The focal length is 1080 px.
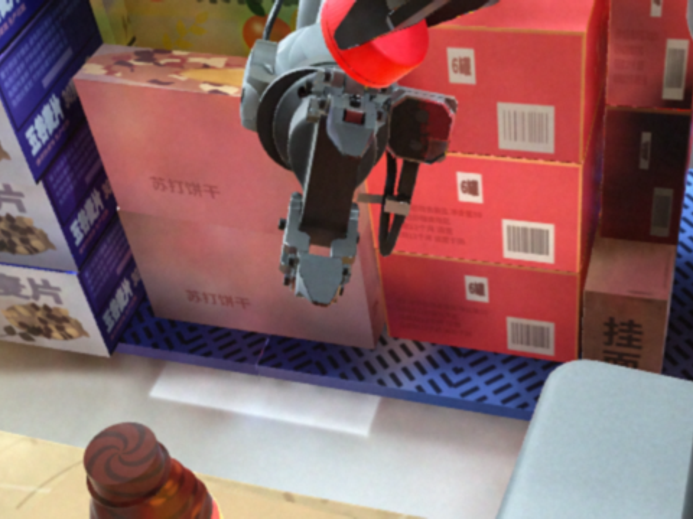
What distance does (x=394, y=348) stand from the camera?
1.897 m

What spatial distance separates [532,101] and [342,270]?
101.7 centimetres

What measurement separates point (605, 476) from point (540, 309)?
41.6 centimetres

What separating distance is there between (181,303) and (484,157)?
2.234ft

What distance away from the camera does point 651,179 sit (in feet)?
5.155

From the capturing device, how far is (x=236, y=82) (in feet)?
5.199

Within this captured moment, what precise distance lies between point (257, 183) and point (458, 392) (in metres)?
0.488

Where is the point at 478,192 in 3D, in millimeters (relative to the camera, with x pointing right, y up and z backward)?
(196, 100, -1620)

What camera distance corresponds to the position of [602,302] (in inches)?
63.31

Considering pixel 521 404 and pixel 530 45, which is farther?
pixel 521 404

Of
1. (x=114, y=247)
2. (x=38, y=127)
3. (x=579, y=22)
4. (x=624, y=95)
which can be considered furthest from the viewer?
(x=114, y=247)

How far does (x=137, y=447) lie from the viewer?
0.481 metres

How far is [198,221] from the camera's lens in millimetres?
1784

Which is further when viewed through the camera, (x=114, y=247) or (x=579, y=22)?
(x=114, y=247)

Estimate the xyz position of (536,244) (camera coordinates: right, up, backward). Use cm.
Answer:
(28.8, 2.3, -165.7)

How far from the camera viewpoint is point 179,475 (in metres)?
0.499

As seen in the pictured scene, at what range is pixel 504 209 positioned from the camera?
162.8cm

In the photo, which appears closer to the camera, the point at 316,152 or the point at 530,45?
the point at 316,152

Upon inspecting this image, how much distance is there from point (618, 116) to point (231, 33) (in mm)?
641

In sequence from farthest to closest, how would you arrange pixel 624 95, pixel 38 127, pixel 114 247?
pixel 114 247 → pixel 38 127 → pixel 624 95

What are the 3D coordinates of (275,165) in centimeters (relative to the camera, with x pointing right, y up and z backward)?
(-10.8, 14.2, -163.0)

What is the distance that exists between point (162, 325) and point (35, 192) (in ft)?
1.346

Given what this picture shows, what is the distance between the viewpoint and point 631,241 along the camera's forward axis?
65.47 inches
